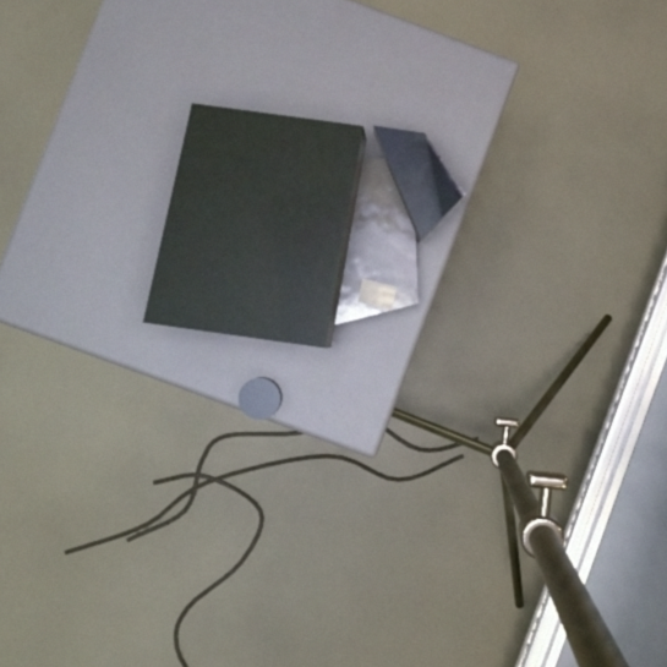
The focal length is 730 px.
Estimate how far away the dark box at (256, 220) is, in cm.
73.3
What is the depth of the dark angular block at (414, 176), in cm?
75.7
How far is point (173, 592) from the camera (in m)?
1.12
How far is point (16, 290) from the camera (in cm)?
77.5
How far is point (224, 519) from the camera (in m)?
1.13
